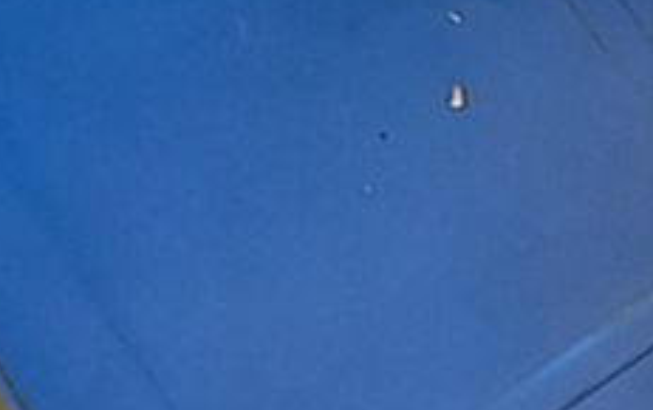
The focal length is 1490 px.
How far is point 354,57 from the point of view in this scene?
23.0 centimetres

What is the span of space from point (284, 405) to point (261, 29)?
2.33 inches

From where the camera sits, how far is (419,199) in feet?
0.729

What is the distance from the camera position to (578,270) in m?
0.219

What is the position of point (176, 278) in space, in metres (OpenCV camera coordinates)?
(-0.022, 0.011, 0.217)

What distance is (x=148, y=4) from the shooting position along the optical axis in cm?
23.2

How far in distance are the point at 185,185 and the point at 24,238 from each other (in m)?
0.025

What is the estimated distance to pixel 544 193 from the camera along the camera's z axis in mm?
223

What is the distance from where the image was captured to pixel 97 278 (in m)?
0.217

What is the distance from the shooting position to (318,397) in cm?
21.1

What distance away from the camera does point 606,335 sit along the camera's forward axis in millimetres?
216

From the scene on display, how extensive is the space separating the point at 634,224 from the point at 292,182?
0.051m

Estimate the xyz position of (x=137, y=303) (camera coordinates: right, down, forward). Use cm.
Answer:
(-2.7, 1.4, 21.5)

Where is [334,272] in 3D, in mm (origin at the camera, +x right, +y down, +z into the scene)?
(1, 10, 218)

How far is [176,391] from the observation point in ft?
0.693
